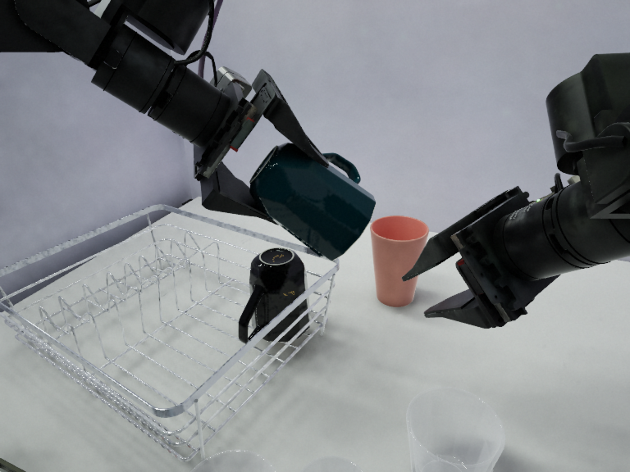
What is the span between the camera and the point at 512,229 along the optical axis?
0.320 meters

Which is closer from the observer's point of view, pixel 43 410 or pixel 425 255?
pixel 425 255

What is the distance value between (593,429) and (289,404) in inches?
13.49

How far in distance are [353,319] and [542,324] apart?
281mm

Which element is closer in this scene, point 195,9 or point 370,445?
point 195,9

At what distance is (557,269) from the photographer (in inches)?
11.87

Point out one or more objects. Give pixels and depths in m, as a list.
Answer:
- clear cup (441, 426): 0.429 m
- dark teal mug (340, 220): 0.402 m
- clear dish rack (175, 410): 0.369 m

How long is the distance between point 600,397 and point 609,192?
418 millimetres

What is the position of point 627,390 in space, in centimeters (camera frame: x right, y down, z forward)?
(38.2, 18.9, 51.3)

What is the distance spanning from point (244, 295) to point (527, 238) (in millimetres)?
504

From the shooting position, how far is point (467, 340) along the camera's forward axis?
23.65 inches

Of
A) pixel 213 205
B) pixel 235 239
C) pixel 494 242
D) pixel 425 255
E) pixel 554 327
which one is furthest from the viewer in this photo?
pixel 235 239

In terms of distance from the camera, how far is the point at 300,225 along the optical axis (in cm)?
40.8

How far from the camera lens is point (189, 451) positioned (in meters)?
0.460

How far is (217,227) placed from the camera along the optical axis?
3.137 ft

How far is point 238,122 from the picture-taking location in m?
0.370

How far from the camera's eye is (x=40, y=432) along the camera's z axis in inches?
19.24

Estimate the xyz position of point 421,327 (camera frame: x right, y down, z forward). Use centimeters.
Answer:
(15.9, 13.7, 62.9)
